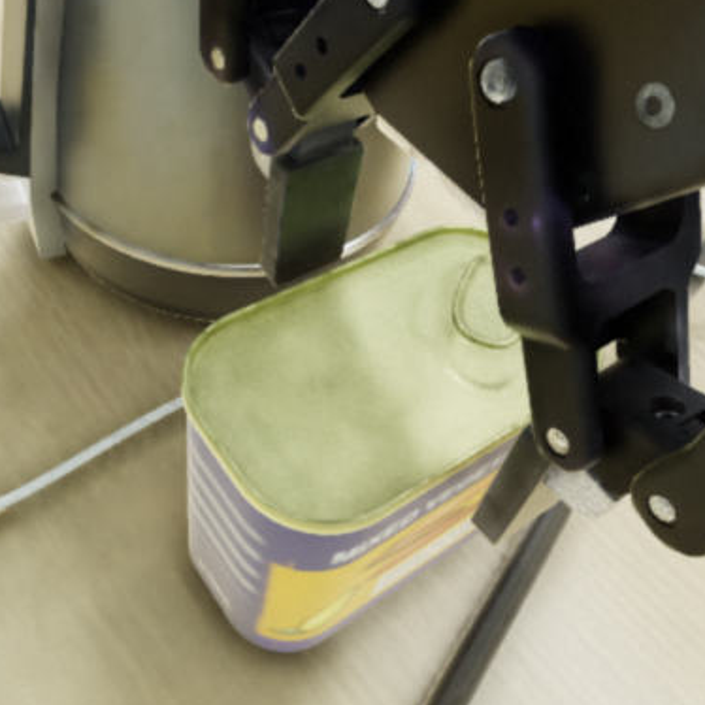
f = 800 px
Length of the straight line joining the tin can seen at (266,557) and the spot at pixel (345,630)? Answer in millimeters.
66
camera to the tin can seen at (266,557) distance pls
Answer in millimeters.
169
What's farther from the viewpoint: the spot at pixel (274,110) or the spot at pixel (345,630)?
spot at pixel (345,630)
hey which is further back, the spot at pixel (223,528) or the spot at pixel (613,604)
spot at pixel (613,604)
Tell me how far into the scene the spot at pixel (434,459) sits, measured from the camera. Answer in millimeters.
167
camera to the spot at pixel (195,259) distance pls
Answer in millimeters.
254
